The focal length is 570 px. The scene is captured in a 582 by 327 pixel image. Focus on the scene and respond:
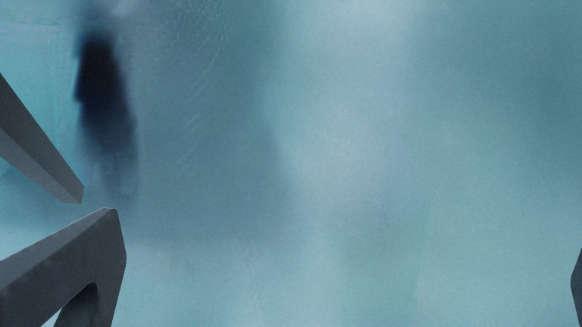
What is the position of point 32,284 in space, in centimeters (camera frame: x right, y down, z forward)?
(-3.6, 1.7, 8.1)

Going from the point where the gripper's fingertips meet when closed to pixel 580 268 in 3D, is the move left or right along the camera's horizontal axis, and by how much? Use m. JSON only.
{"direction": "right", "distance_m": 0.044}

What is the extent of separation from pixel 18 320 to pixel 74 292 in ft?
0.052

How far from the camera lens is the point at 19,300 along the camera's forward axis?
78 mm

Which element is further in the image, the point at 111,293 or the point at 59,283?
the point at 111,293

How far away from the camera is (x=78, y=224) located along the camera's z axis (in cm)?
10.0

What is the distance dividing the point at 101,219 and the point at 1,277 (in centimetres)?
2.7

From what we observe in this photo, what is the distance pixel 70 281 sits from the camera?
0.092m

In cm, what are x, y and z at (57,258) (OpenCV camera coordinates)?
(-3.6, 1.4, 8.7)

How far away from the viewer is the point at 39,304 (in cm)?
8.3

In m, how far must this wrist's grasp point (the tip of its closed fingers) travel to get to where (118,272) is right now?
0.045

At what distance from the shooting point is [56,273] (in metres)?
0.087

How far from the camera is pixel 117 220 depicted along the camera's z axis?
112 millimetres

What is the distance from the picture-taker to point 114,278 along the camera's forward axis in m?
0.112

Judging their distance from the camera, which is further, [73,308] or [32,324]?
[73,308]

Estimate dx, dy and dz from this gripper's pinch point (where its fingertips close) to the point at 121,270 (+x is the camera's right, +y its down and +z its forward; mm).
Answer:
(-45, 6, 2)

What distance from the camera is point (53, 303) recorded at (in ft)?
0.286

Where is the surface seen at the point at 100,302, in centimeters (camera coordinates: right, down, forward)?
(-3.5, 2.5, 10.5)

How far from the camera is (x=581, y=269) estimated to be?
109mm

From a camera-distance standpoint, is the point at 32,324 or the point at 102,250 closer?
the point at 32,324
